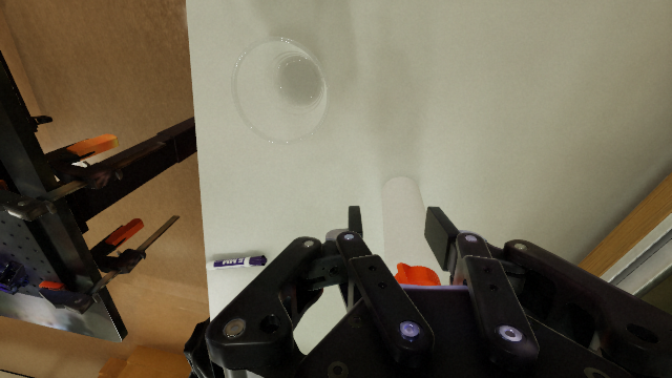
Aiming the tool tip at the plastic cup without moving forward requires 11 cm left and 7 cm up.
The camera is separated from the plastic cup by 32 cm.
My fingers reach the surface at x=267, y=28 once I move 12 cm left, 14 cm up and 18 cm forward.
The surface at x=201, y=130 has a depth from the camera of 36 cm.
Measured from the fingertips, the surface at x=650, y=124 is 35 cm away.
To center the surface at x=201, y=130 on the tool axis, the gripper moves 23 cm left and 3 cm up.
